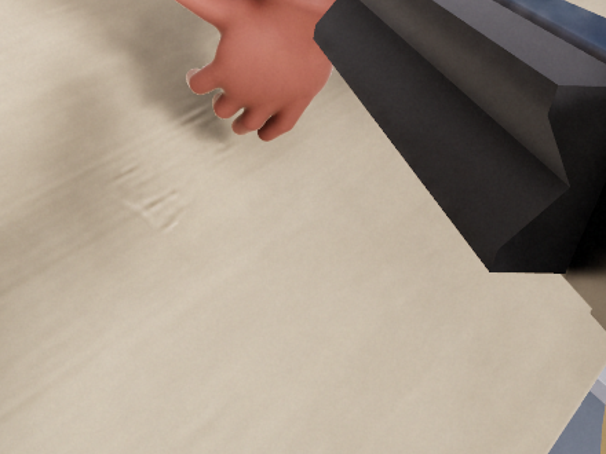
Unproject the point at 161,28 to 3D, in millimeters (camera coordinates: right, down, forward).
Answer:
(-61, -85, 256)

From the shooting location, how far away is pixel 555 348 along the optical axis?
9.38 inches

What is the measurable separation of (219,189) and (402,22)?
0.452 ft

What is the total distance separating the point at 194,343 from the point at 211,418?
0.068 feet

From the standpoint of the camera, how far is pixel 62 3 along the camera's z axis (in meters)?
0.243

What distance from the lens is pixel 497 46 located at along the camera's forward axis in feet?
0.219

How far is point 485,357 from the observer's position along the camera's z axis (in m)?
0.225

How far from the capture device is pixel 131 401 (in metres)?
0.171

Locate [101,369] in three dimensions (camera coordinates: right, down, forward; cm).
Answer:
(-5.6, 3.8, 17.2)

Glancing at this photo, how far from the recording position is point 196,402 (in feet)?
0.586

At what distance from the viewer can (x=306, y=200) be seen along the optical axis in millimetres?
233

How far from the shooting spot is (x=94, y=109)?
0.218 metres

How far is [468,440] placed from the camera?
0.207 m

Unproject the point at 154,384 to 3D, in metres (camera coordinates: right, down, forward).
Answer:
(-0.042, 0.042, 0.176)
